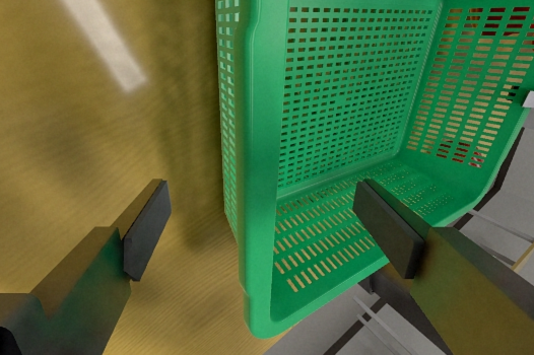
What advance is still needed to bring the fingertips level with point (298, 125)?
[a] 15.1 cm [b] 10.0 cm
[a] 15.1 cm
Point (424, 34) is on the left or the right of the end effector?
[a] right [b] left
[a] right
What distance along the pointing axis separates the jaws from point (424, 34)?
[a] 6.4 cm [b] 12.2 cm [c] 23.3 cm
[c] 23.3 cm
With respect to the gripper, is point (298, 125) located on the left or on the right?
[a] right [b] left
[a] right
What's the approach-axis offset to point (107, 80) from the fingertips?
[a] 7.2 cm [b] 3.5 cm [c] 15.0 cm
[a] 7.2 cm
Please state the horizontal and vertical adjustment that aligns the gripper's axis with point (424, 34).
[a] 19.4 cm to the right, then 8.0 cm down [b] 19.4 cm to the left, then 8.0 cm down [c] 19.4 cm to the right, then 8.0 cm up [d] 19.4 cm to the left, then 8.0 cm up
[c] 19.4 cm to the right, then 8.0 cm up
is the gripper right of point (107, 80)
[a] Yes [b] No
[a] Yes
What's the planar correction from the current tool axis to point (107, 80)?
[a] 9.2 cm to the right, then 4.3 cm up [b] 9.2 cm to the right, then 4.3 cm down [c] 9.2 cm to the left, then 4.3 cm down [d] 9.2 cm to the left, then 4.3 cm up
[d] 9.2 cm to the left, then 4.3 cm up
